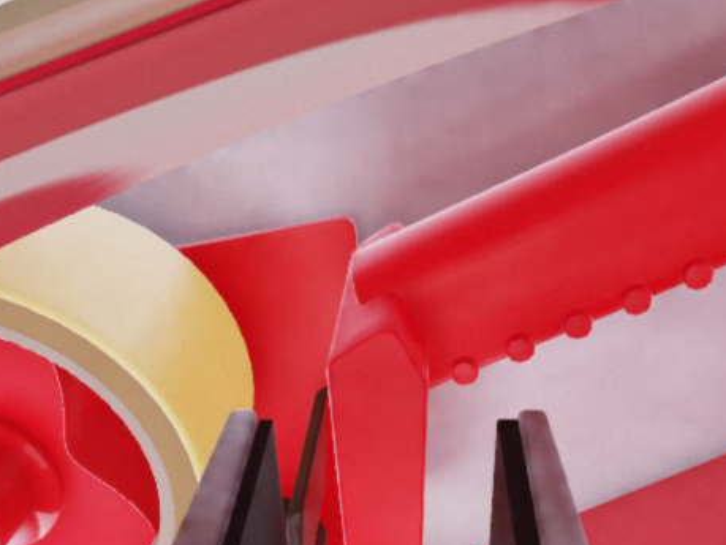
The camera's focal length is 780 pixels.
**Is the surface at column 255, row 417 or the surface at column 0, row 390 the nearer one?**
The surface at column 255, row 417

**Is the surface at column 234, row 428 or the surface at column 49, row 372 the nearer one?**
The surface at column 234, row 428

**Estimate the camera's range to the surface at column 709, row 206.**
12.8 cm

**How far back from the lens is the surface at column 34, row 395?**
14.4 cm

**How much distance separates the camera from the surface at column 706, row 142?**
12.6 cm

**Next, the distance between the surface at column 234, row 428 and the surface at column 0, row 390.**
5.8 cm

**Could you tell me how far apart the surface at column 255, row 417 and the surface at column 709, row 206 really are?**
8.2 cm

